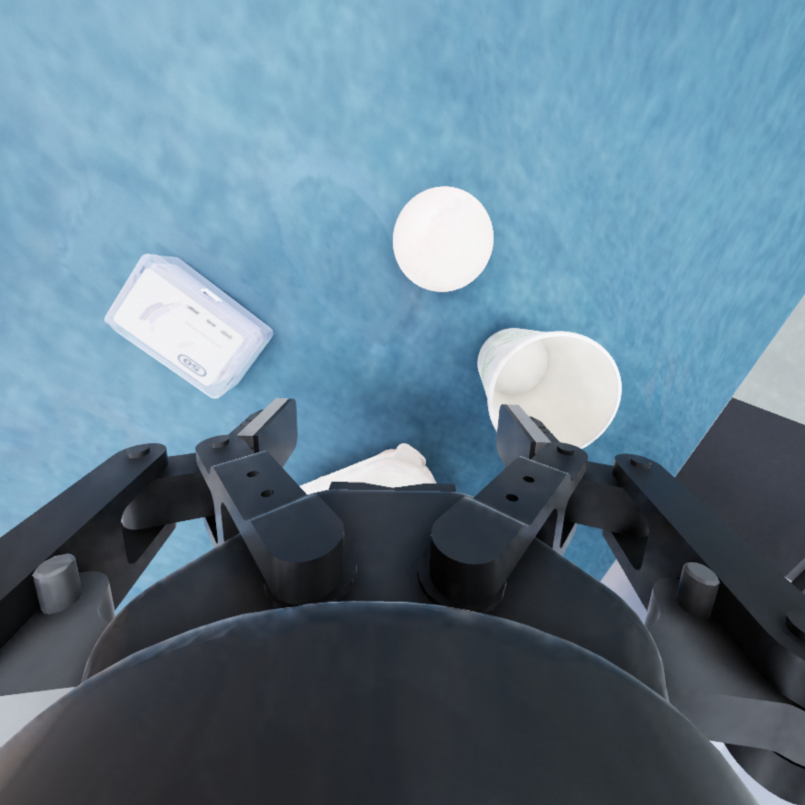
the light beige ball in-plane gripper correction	right: 3.1 cm, up: 7.8 cm
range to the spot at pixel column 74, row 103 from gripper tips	29.4 cm
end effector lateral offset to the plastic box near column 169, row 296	left: 14.9 cm
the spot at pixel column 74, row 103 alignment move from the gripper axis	left: 21.0 cm, up: 16.9 cm
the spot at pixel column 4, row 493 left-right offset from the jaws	left: 33.0 cm
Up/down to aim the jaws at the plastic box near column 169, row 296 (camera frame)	up
